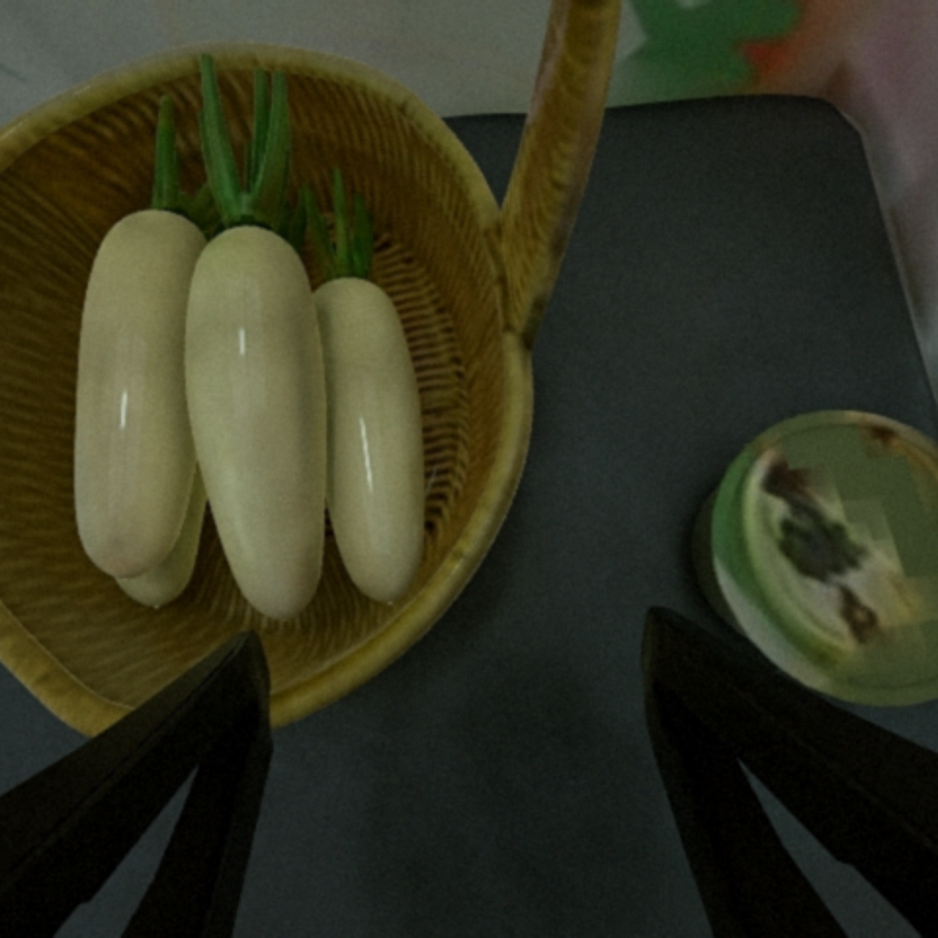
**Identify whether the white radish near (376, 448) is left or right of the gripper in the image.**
left

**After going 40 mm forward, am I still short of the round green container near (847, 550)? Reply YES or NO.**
YES

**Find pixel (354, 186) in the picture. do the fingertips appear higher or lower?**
lower

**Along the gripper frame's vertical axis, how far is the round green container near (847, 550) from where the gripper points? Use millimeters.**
down: 46

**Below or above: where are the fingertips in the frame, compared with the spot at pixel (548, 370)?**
below

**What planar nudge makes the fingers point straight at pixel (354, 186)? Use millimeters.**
left: 41, up: 86

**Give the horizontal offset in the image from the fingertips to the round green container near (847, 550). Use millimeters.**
right: 160

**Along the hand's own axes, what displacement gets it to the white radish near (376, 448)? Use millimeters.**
left: 24, down: 10, forward: 116

